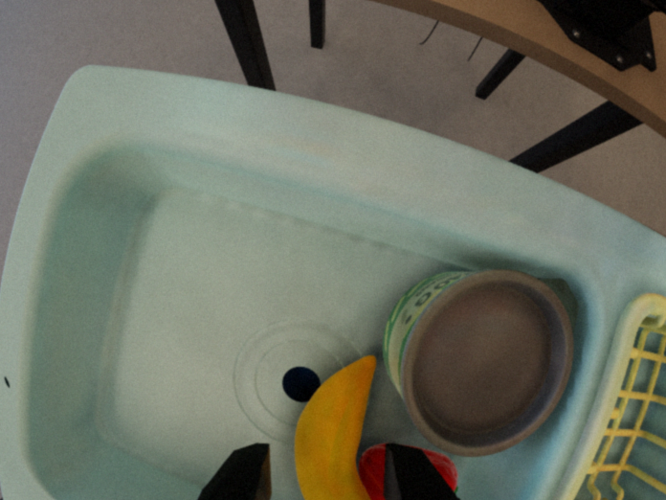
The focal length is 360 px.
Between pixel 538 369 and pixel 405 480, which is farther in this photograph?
pixel 538 369

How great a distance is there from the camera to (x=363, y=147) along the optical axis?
0.11m

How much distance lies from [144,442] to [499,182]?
20.6cm

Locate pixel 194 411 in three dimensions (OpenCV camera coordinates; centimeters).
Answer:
(-6.9, 8.1, 16.0)

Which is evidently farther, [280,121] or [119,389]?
[119,389]

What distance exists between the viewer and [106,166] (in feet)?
0.39

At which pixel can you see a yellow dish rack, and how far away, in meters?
(612,381), 0.101 meters

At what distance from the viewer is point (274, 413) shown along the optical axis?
164 millimetres

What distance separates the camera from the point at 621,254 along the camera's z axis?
0.362 ft

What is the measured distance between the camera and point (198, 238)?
0.540 ft

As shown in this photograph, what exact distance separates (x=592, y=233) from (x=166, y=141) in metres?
0.15

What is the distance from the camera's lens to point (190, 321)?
162 millimetres

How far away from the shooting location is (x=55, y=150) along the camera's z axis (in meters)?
0.11

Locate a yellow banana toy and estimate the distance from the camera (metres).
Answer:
(316,442), 0.133 metres

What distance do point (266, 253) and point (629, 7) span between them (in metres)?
0.33

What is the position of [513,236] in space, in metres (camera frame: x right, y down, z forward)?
(0.059, -0.004, 0.110)

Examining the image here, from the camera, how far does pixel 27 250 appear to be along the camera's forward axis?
10.4 centimetres

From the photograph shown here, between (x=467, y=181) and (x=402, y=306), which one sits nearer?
(x=467, y=181)

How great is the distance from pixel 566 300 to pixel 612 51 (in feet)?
0.89
